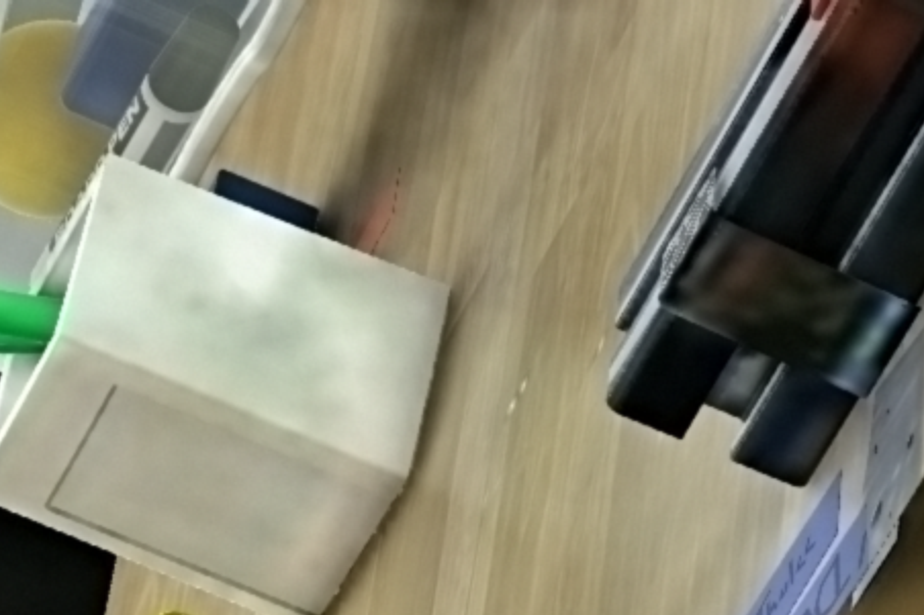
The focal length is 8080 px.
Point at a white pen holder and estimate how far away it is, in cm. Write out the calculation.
Location: (272, 446)
Edge pixels: (55, 330), (410, 472)
Size in pixels = sqrt((410 - 55)**2 + (472 - 330)**2) = 382 px
Real size ~ 9.6 cm
Distance from the camera = focal length * real size / size in pixels = 8080 * 9.6 / 382 = 203.1 cm
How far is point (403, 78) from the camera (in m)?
2.25
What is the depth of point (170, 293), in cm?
201.4
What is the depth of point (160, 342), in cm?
200.4
